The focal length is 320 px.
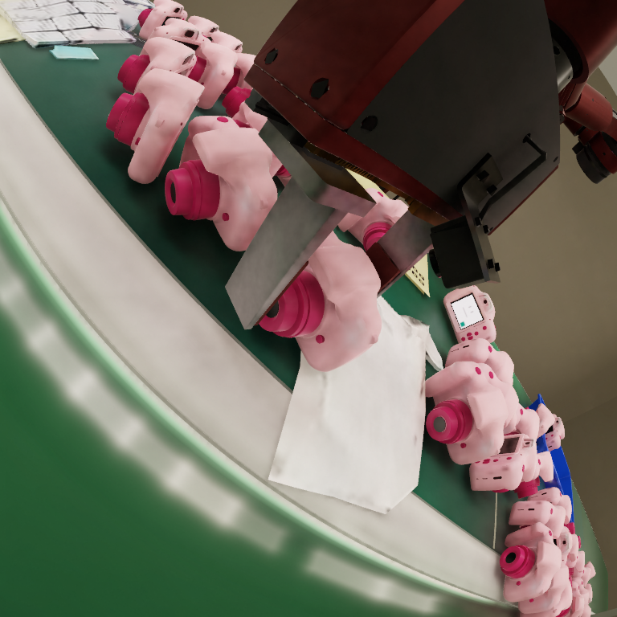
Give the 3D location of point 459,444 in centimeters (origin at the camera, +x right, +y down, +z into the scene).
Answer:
(12.4, 11.2, 22.4)

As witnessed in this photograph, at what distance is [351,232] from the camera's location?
0.319 meters

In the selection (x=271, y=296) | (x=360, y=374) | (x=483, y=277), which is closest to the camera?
(x=483, y=277)

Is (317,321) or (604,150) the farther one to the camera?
(604,150)

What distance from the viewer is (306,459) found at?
147 millimetres

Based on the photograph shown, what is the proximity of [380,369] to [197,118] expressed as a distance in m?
0.211

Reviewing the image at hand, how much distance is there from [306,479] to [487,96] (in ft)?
0.559

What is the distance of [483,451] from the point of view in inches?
8.03

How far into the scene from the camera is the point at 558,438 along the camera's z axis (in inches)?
16.09

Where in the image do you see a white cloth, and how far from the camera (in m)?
[373,428], 0.192 m

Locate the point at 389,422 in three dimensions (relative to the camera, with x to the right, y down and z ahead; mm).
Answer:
(55, 77, 202)

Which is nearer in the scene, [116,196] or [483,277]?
[483,277]

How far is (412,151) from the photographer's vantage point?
0.241 ft

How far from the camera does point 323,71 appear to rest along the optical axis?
0.054 metres

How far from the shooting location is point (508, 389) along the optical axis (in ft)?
0.796

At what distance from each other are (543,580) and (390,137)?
0.366 meters

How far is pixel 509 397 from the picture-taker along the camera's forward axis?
0.779ft
